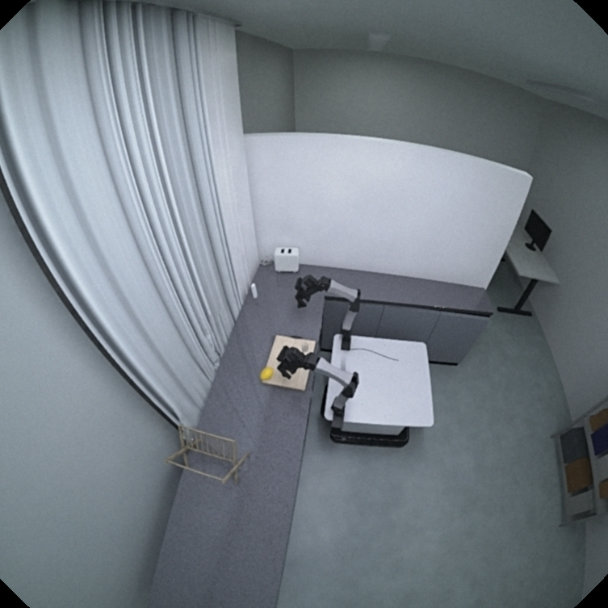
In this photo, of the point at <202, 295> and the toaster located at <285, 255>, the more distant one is the toaster located at <285, 255>.
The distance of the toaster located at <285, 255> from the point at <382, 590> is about 2.87 m.
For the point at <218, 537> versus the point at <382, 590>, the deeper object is the point at <382, 590>.
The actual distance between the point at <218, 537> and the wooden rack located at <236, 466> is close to 0.44 m.
